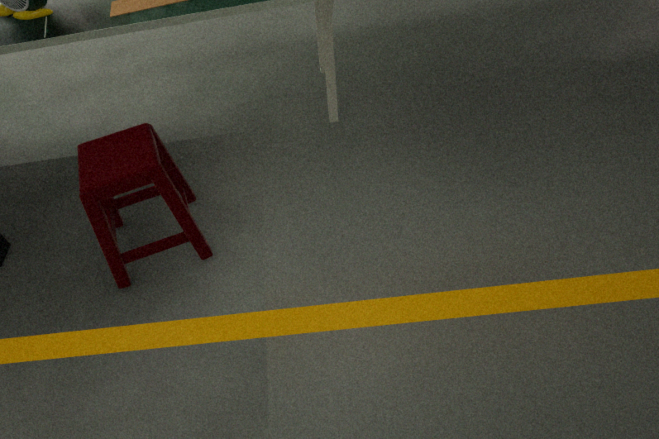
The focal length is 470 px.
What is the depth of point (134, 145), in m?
1.57
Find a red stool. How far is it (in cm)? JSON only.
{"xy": [121, 174], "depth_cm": 148.0}
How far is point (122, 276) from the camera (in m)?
1.70
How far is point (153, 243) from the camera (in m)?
1.68
